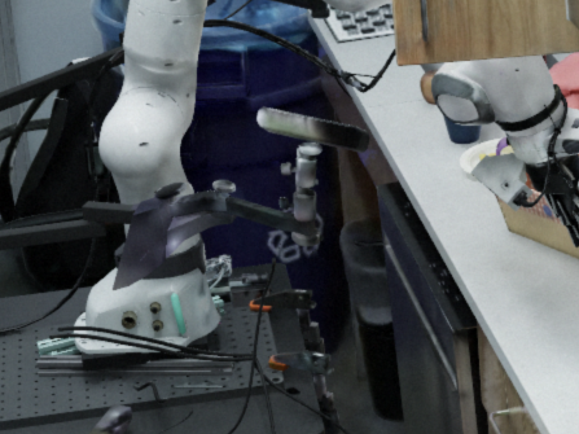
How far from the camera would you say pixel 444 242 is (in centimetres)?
336.1

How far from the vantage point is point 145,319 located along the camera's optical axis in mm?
3248

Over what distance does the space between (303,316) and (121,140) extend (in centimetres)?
51.4

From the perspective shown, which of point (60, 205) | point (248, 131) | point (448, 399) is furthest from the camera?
point (248, 131)

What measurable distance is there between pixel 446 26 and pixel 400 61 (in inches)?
2.78

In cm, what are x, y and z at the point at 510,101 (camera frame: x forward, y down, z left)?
(288.0, -15.4, -29.6)

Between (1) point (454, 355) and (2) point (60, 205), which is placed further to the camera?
(2) point (60, 205)

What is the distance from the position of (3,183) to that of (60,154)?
6.64 inches

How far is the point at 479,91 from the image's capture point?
290.1cm

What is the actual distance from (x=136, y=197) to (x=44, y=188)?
3.816 ft

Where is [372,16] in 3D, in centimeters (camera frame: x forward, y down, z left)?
(440.4, -41.0, -16.9)

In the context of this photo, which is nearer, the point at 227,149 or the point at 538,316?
the point at 538,316

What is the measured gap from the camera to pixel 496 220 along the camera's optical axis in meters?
3.421

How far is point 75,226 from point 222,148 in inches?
66.62

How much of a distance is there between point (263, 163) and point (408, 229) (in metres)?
1.133

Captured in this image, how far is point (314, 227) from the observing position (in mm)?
2856

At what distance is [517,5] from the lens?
2.613 meters

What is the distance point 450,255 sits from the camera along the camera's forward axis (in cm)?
331.5

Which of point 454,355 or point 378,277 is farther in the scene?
point 378,277

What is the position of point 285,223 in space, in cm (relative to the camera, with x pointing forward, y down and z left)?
(285.9, 0.9, 0.5)

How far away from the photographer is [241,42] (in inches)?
177.94

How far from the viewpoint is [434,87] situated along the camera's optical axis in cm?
295.6

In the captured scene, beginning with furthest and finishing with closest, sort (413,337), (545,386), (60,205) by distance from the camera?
(60,205) → (413,337) → (545,386)
